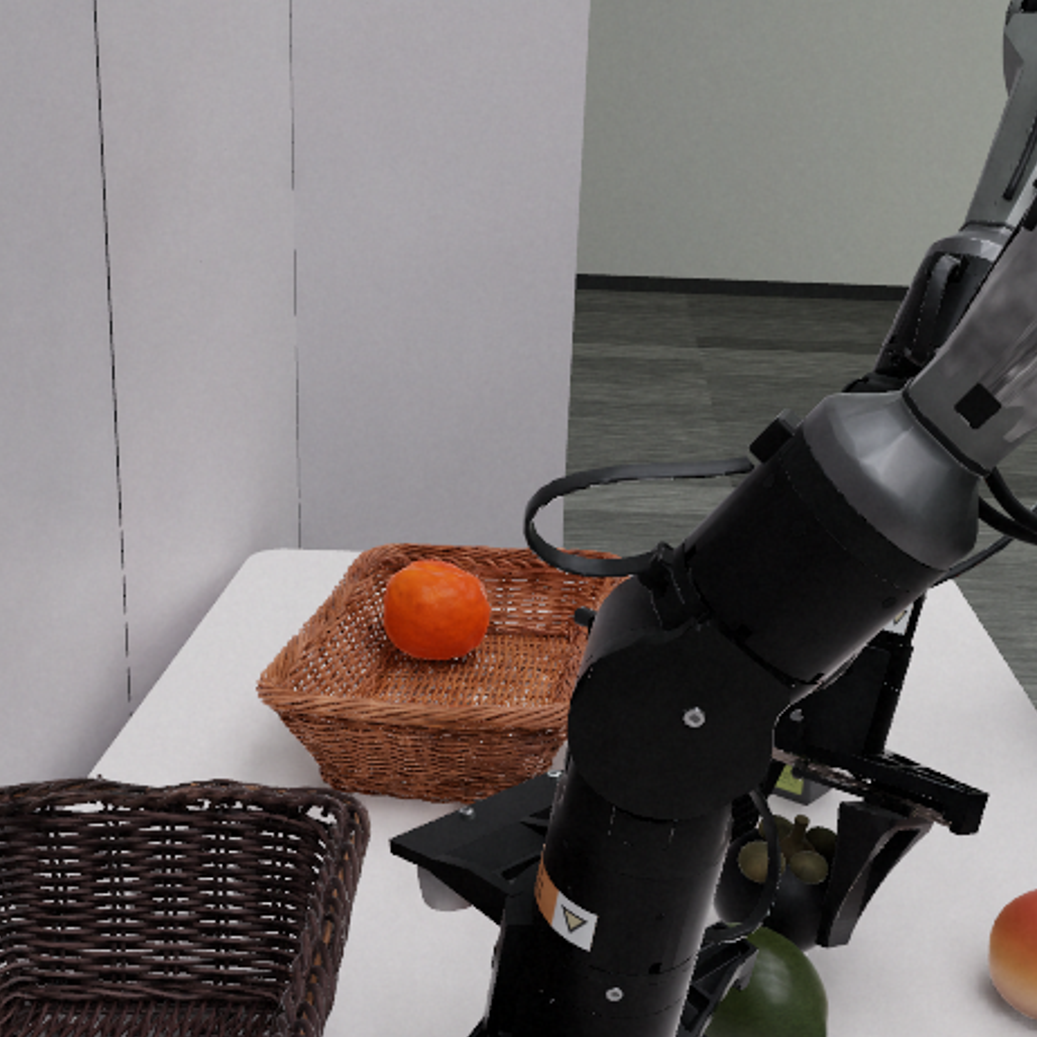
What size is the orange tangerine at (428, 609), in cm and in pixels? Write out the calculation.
Physical size ≈ 7.3 cm
Opposite edges: (384, 609), (491, 609)
Apparent size = 491 - 384 = 107 px
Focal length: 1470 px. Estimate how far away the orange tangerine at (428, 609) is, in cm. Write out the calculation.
Distance from the camera = focal length * physical size / apparent size = 1470 * 7.3 / 107 = 100.3 cm
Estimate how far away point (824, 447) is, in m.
0.378
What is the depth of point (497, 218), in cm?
154.0
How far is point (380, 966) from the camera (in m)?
0.707
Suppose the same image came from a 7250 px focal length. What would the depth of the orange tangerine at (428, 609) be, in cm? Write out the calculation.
Distance from the camera = focal length * physical size / apparent size = 7250 * 7.3 / 107 = 494.6 cm
